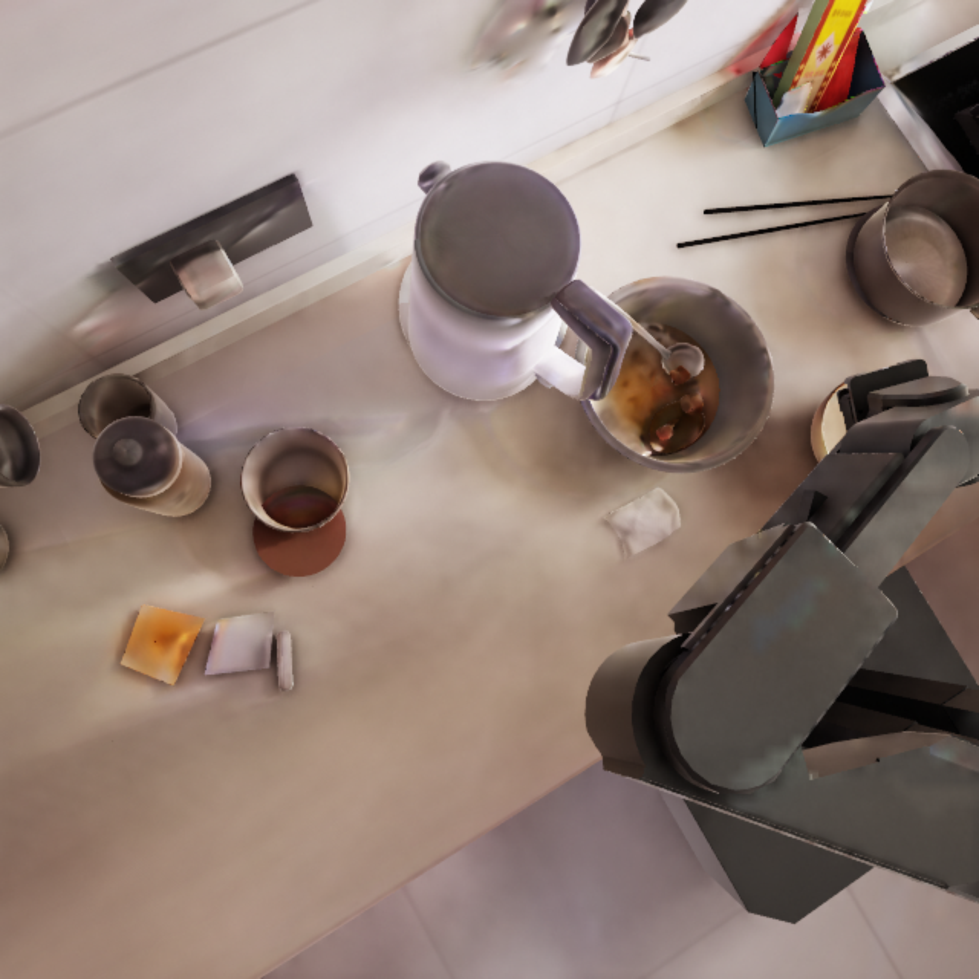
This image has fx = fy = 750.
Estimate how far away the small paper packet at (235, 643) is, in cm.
72.5
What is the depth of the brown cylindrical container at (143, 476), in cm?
67.0
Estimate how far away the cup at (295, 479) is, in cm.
77.5
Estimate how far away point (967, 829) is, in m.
0.447
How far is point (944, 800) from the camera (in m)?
0.449
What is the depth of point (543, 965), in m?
1.529
